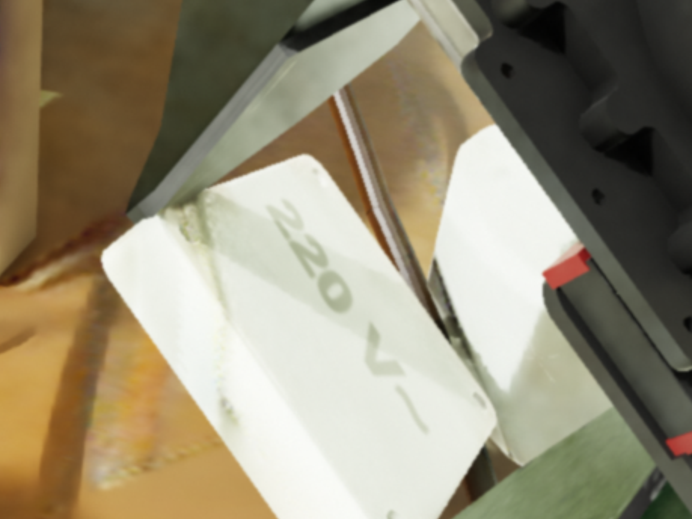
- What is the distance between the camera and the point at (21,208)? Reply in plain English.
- Depth: 431 mm.
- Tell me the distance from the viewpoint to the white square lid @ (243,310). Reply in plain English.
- Approximately 217 mm.
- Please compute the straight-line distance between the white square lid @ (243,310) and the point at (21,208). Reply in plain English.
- Around 237 mm.
